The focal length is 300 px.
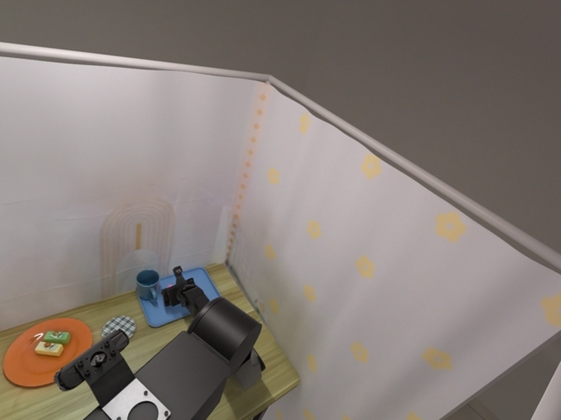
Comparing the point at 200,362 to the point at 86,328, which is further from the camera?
the point at 86,328

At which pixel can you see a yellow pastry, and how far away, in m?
(56, 350), 0.954 m

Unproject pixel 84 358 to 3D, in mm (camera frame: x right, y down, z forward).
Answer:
(-268, 204, 418)

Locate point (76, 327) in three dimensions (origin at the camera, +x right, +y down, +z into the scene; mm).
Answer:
(-698, 402, 1041)

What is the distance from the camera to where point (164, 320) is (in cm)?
115.5

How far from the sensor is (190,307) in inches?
41.13

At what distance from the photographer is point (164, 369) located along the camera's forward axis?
47.9 centimetres

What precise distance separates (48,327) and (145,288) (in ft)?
1.026

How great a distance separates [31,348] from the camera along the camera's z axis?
96.5cm

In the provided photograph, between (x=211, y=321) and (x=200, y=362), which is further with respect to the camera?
(x=211, y=321)

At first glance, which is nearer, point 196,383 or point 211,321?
point 196,383

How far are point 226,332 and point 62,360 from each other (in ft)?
2.471

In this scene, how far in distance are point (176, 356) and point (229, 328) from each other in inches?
4.00

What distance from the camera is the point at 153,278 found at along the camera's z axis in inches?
48.11

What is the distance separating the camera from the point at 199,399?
458 mm

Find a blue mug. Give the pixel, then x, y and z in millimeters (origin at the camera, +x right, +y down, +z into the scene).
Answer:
[148,278], at (-529, 276, 1220)

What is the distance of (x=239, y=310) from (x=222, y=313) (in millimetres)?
40

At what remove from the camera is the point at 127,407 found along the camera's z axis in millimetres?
424

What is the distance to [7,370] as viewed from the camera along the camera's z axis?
0.893 meters
